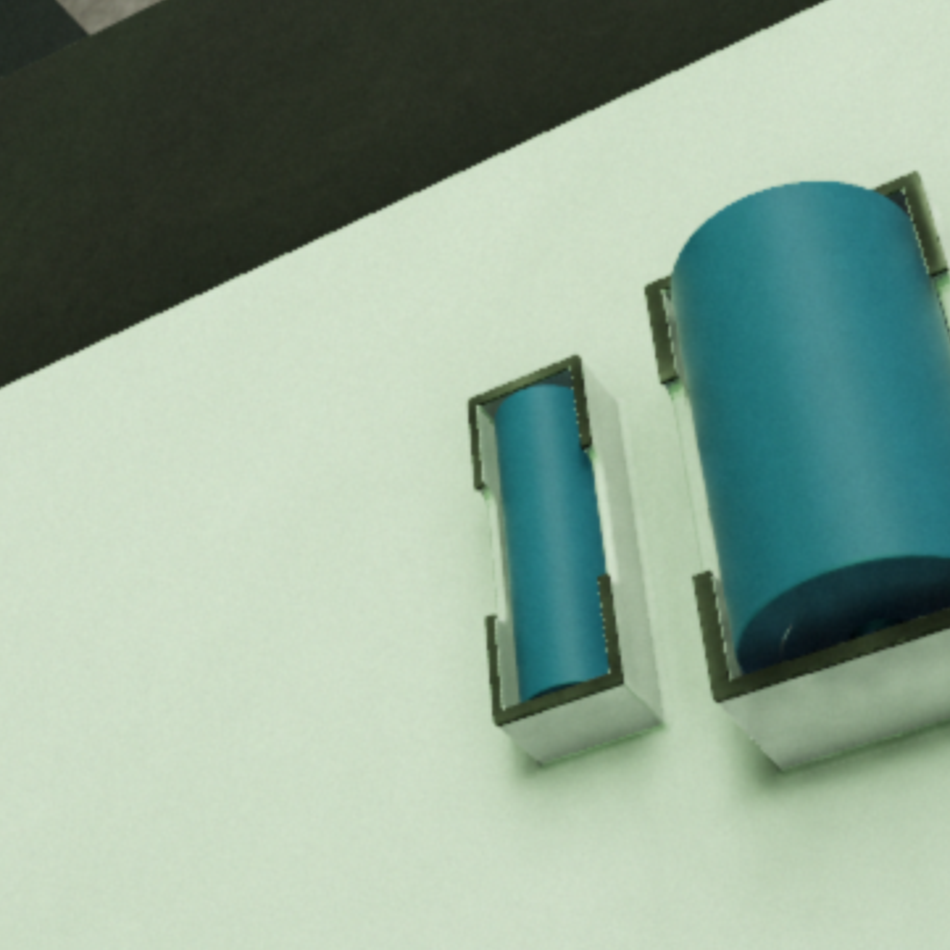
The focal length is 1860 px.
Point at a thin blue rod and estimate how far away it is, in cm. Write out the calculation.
Position in the image: (538, 575)
Endpoints: (505, 546), (602, 537)
Apparent span = √((602 − 505)² + (546 − 537)²) = 97 px
Real span ≈ 1.3 cm
Depth = focal length × real span ÷ apparent span = 1860 × 1.3 ÷ 97 = 24.9 cm
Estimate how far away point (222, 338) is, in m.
0.332
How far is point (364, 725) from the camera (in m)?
0.267
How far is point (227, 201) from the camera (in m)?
0.365
